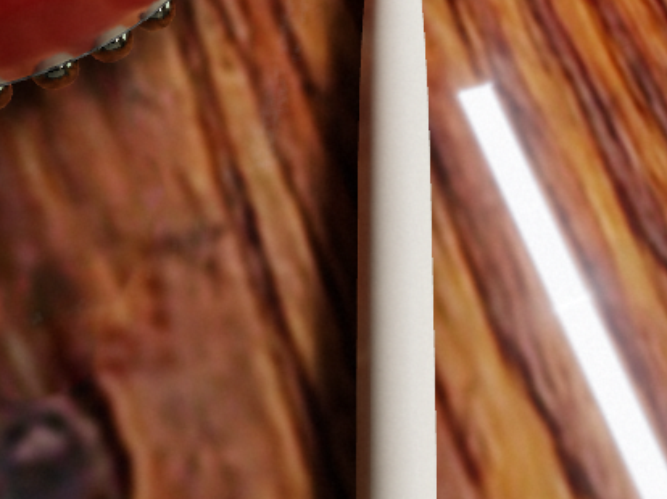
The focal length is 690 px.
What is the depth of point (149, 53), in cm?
14.6
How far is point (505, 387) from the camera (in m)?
0.149
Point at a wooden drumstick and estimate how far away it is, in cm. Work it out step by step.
Position in the image: (400, 256)
Opposite edges: (357, 330), (433, 330)
Span in pixels = 433 - 357 = 76 px
Physical span ~ 1.4 cm
Distance from the camera = focal length * physical span / span in pixels = 690 * 1.4 / 76 = 12.7 cm
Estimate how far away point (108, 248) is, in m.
0.134
